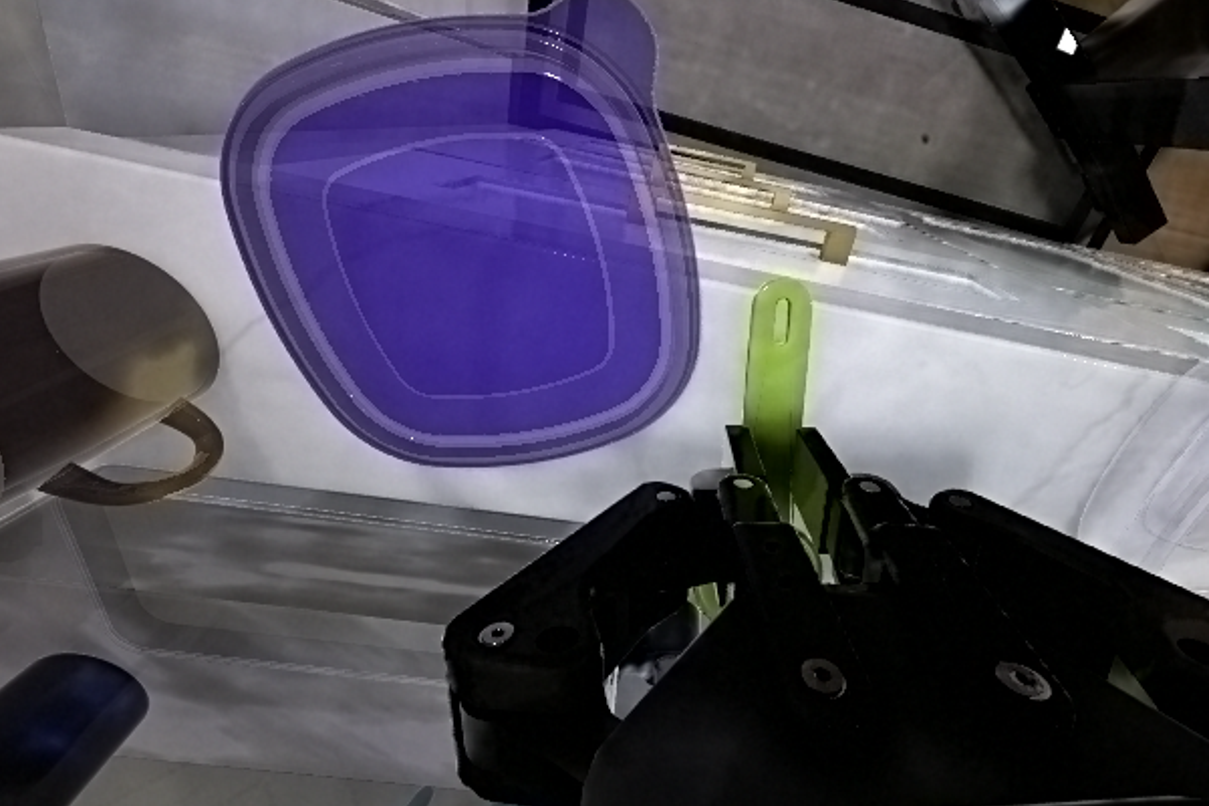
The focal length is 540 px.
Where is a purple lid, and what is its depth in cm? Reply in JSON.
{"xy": [456, 168], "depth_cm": 19.8}
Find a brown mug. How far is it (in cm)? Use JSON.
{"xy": [9, 353], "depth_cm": 16.2}
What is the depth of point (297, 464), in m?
0.26
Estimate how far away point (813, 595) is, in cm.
8.2
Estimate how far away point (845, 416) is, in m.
0.24
